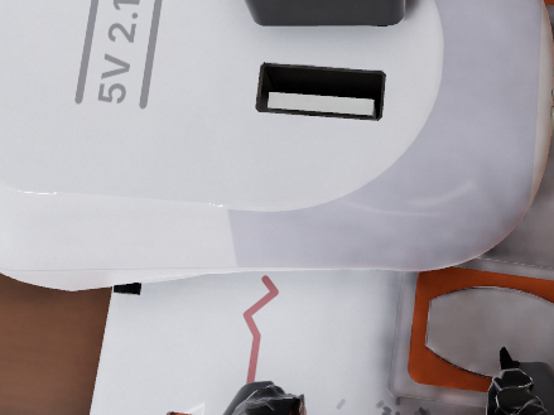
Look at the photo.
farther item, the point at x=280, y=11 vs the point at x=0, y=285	The point at x=0, y=285
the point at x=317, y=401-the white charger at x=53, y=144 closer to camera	The white charger at x=53, y=144
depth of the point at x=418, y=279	5 inches
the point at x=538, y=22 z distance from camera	4 inches
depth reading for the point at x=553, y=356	5 inches
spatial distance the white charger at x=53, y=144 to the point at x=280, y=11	1 inch
